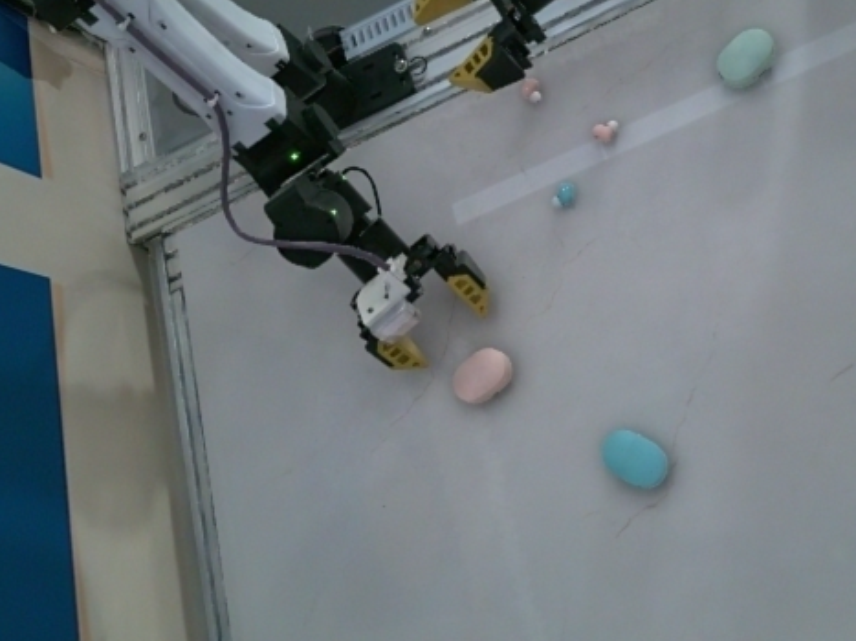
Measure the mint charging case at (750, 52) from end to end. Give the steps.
Actual size ~ 6.1 cm
Edge pixels: (724, 80), (769, 34)
Size in the image = sqrt((769 - 724)**2 + (80 - 34)**2) = 64 px
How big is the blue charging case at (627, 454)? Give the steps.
Actual size ~ 6.1 cm
Edge pixels: (605, 441), (665, 477)
Size in the image = sqrt((665 - 605)**2 + (477 - 441)**2) = 70 px
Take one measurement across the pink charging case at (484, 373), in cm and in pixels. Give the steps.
Actual size ~ 6.0 cm
Edge pixels: (460, 398), (503, 354)
Size in the image = sqrt((503 - 460)**2 + (398 - 354)**2) = 62 px
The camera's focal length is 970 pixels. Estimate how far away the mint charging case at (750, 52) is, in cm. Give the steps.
Depth = focal length * actual size / size in the image = 970 * 6.1 / 64 = 92.5 cm
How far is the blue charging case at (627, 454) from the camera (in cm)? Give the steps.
Depth = focal length * actual size / size in the image = 970 * 6.1 / 70 = 84.5 cm
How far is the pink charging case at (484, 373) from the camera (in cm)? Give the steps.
Depth = focal length * actual size / size in the image = 970 * 6.0 / 62 = 93.9 cm
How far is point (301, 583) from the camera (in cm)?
96.9
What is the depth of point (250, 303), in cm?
109.2
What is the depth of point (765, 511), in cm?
83.1
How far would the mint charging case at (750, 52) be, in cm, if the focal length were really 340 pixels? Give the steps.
Depth = focal length * actual size / size in the image = 340 * 6.1 / 64 = 32.4 cm
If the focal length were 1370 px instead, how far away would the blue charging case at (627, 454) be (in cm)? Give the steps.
Depth = focal length * actual size / size in the image = 1370 * 6.1 / 70 = 119.4 cm
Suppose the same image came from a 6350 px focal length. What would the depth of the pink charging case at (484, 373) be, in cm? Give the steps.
Depth = focal length * actual size / size in the image = 6350 * 6.0 / 62 = 614.5 cm
